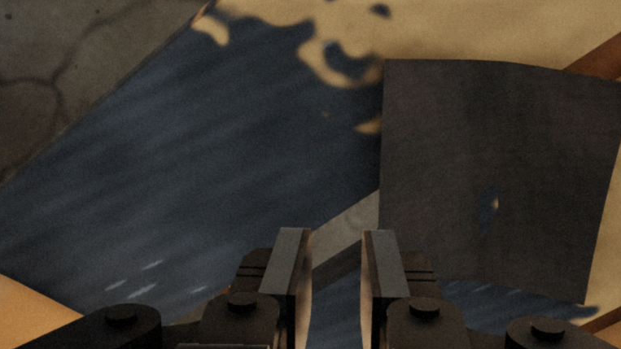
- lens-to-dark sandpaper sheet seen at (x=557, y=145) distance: 23.9 centimetres.
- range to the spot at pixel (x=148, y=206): 26.6 centimetres.
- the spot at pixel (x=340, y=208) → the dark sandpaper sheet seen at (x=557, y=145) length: 7.9 centimetres.
